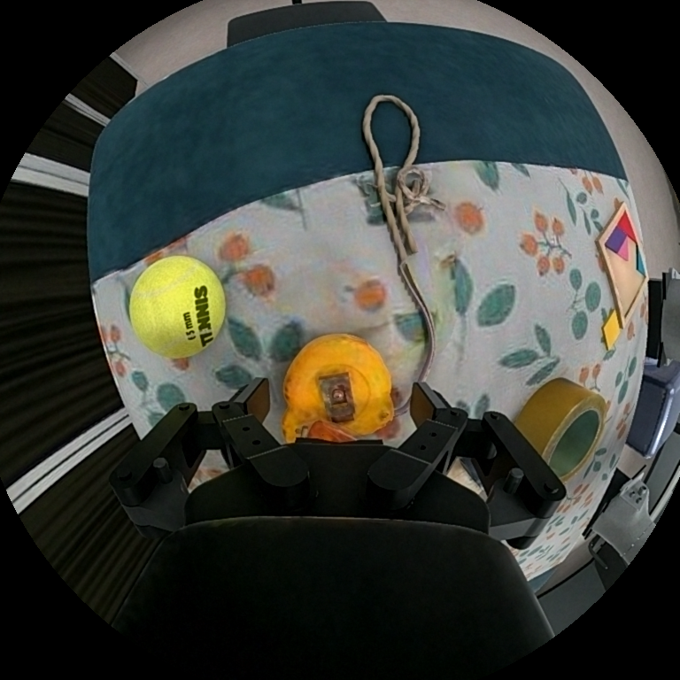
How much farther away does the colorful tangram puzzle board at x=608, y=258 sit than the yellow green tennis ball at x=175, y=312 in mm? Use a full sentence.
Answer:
Behind the yellow green tennis ball at x=175, y=312, at a greater camera distance, sits the colorful tangram puzzle board at x=608, y=258, by 36 mm.
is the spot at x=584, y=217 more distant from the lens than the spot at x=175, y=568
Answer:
yes
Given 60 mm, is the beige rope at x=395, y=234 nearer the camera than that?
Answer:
no
